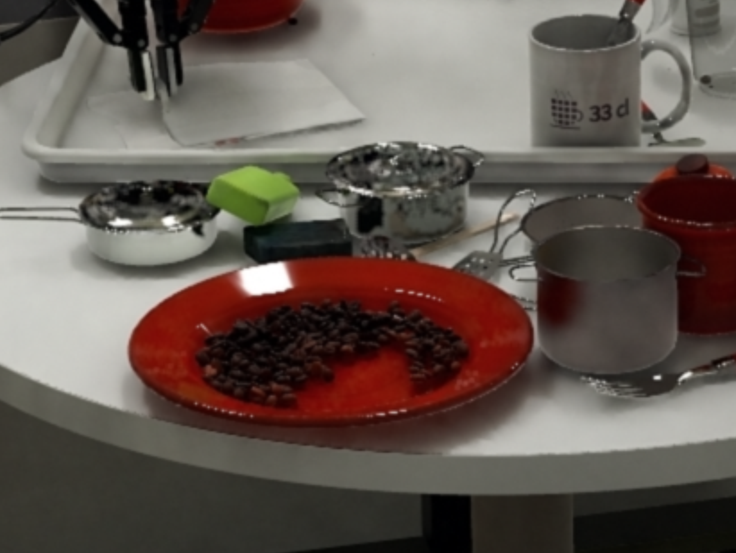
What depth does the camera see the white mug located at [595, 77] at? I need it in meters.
2.68

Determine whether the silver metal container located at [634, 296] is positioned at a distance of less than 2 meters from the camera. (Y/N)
N

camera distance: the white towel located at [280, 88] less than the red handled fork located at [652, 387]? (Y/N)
N

